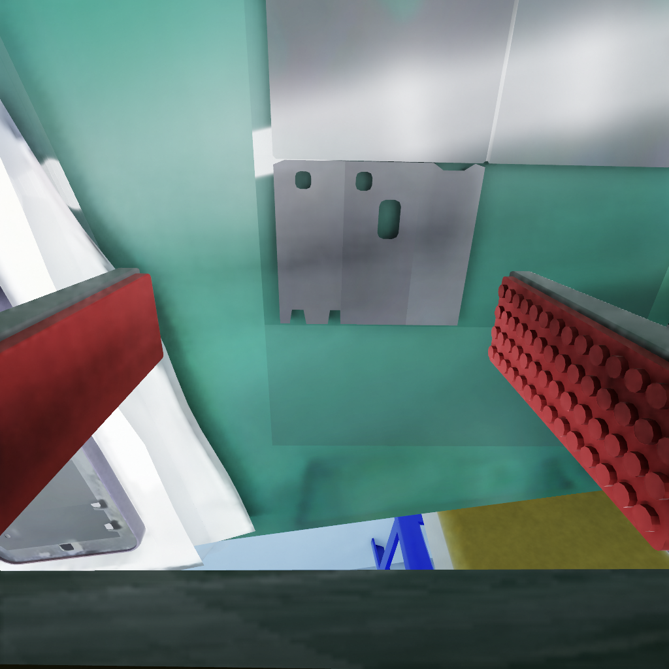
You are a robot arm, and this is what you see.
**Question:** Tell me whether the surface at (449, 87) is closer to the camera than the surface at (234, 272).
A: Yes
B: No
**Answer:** A

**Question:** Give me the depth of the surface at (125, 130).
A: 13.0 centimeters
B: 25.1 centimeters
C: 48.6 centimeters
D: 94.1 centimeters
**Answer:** A

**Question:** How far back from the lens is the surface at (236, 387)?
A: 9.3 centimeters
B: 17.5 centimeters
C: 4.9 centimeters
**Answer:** B

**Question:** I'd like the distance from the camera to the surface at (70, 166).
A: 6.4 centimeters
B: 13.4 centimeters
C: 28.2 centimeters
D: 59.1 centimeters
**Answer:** B

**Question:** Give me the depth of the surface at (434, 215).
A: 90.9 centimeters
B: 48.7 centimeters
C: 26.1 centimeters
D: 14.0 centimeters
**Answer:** D

